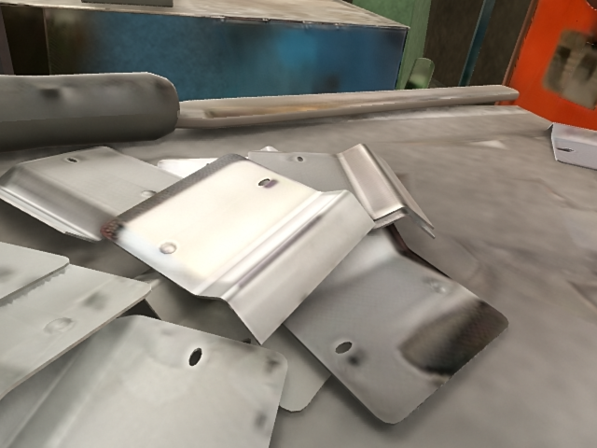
the silver component at (300, 224) depth from viewpoint: 13.8 cm
the silver metal bracket at (67, 205) to the silver component at (300, 224) straight line: 8.3 cm
the point at (400, 104) z-depth: 29.6 cm
the silver metal bracket at (67, 205)/the point at (260, 240) closer to camera: the point at (260, 240)
depth of the point at (261, 312): 11.5 cm
distance from camera to the point at (72, 118): 19.0 cm
the point at (303, 179) depth value: 17.7 cm
viewer distance to the point at (34, 276): 11.7 cm
